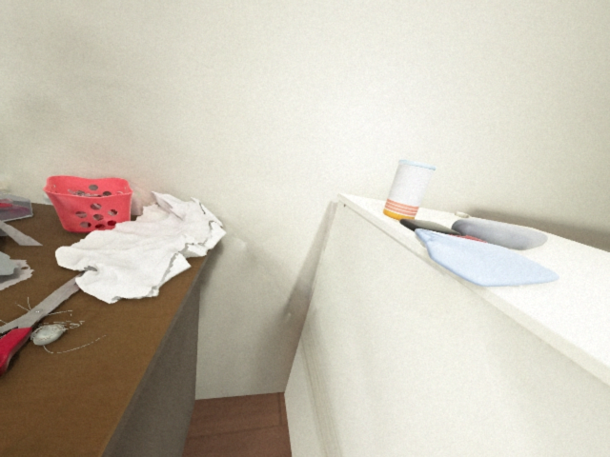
- Give the depth of pixel [328, 97] relative to the camera. Report lengths in cm. A rough figure will do. Digits only.
= 52
- Of the red handled scissors at pixel [12, 337] and the cup at pixel [404, 187], is the latter farther from the camera? Return a boolean.
= True
- Estimate depth: the white cloth at pixel [153, 238]. Report lengths in cm. A rough figure will do. Digits only.
= 39
- Please report the distance between the lens and the coral-red perforated basket at pixel [82, 203]. Report lengths in cm. A rough figure will do. Digits only.
= 37
- Which is nearest the camera out of pixel [39, 38] and pixel [420, 251]?
= pixel [420, 251]
- Distance from pixel [25, 433] to the cup at pixel [404, 187]? Report lengths in cm. A rough figure will do. Digits only.
= 52
